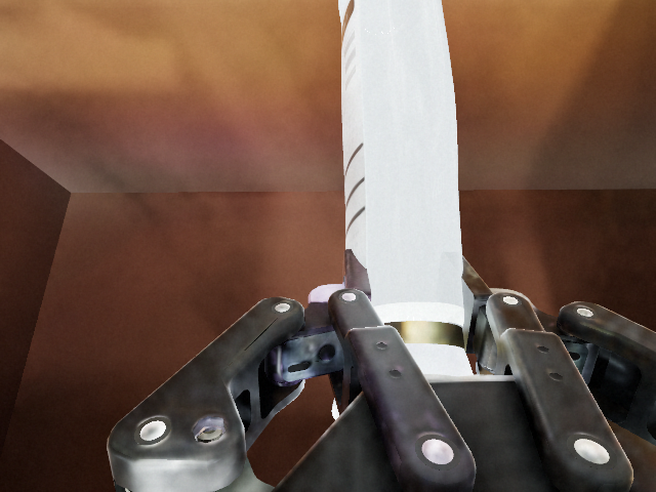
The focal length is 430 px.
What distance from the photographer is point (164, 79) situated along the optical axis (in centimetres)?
30.3

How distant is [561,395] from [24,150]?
1.516 feet

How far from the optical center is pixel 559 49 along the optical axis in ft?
0.884

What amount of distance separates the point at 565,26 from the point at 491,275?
0.725ft

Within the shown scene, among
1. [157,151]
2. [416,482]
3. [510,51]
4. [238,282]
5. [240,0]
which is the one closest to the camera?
[416,482]

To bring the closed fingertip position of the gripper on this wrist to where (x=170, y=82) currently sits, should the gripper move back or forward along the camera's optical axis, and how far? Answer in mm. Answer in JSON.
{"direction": "forward", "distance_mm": 137}

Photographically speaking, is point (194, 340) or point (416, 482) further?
point (194, 340)

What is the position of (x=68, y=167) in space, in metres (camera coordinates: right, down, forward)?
(-0.253, -0.076, 0.420)

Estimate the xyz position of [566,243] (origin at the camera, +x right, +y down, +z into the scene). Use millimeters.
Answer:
(229, -2, 415)

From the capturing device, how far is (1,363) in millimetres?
378

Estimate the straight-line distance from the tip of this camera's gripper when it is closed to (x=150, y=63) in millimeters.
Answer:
232

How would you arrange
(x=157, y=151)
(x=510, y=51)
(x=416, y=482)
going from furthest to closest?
(x=157, y=151)
(x=510, y=51)
(x=416, y=482)

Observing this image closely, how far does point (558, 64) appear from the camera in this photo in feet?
0.920

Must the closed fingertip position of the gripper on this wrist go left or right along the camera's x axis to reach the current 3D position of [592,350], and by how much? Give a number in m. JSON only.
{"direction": "right", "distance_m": 0.042}

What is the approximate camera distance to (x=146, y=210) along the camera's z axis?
1.498 feet

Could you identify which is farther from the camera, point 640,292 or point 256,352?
point 640,292

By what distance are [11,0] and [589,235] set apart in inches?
19.02

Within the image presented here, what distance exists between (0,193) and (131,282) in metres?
0.133

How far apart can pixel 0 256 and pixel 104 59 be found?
211mm

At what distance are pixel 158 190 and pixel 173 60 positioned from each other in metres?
0.200

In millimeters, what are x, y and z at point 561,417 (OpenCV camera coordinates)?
(40, 30, 75)

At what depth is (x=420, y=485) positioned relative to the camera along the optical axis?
0.208 ft

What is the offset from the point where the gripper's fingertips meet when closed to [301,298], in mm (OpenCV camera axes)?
(-53, 40, 243)

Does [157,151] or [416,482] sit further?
[157,151]

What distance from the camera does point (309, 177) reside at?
0.426m

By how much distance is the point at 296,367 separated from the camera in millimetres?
117

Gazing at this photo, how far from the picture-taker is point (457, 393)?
0.294 ft
